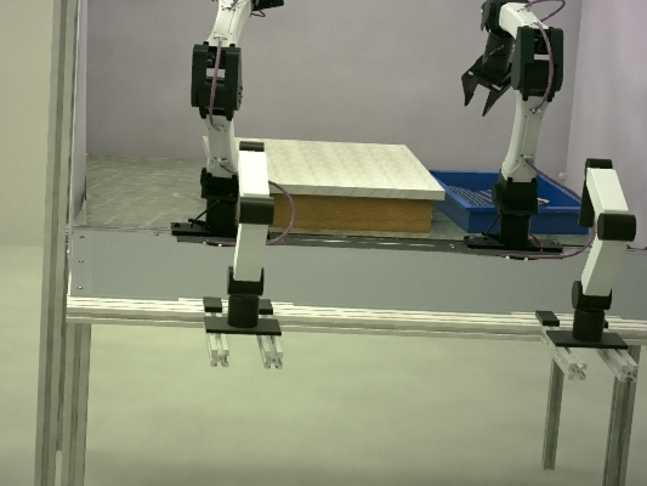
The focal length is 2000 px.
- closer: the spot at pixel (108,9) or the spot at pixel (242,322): The spot at pixel (242,322).
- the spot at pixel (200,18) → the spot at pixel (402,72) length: 50 centimetres.
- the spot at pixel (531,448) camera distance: 524 centimetres.
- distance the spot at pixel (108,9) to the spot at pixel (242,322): 151 centimetres.
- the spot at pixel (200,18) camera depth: 474 centimetres.
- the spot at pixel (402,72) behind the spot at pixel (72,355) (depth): 125 centimetres.
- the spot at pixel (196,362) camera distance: 575 centimetres.
